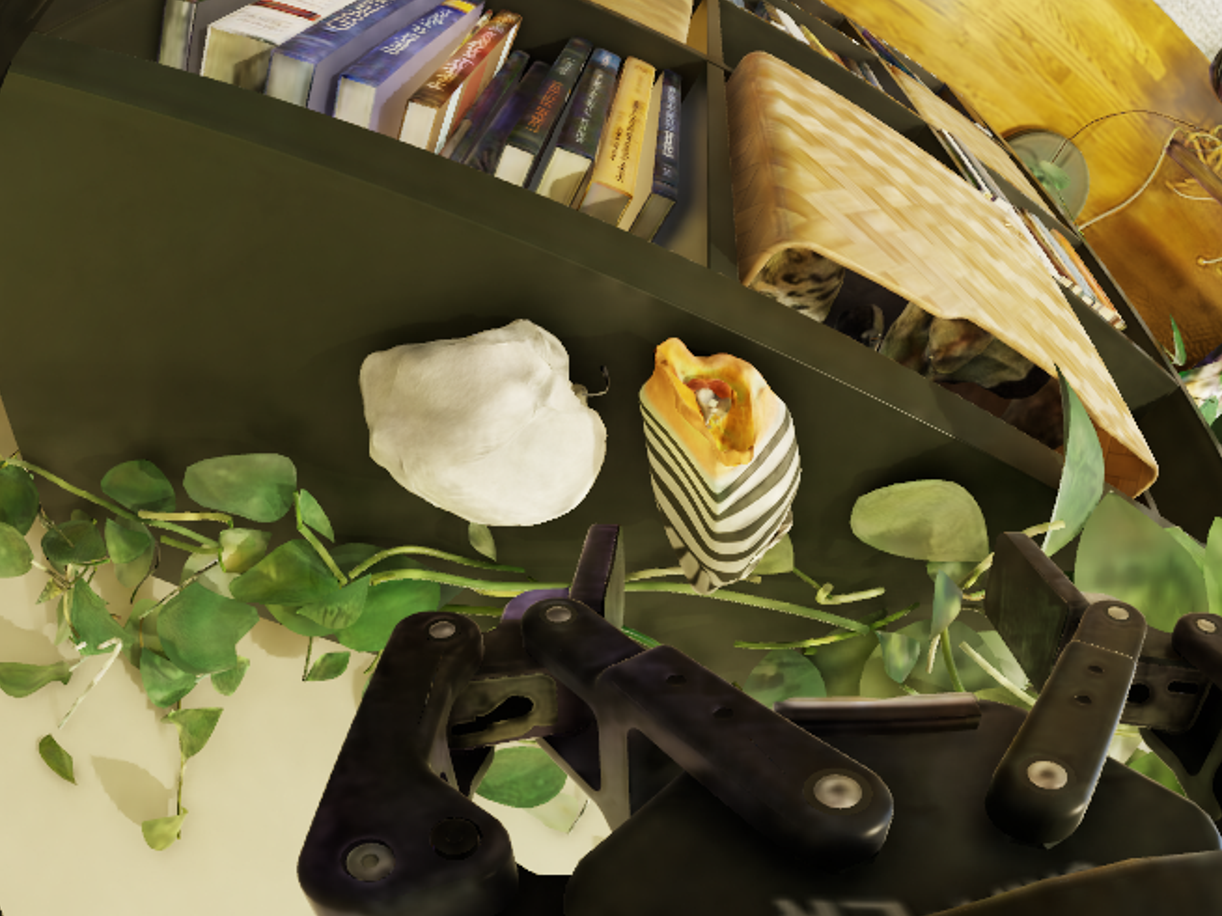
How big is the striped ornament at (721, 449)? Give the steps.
Actual size ≈ 9.2 cm
Endpoints: (706, 356), (743, 578)
Size in pixels = √((743 - 706)² + (578 - 356)²) = 225 px
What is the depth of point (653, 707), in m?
0.083
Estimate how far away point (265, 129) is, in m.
0.200
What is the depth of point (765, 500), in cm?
27.1
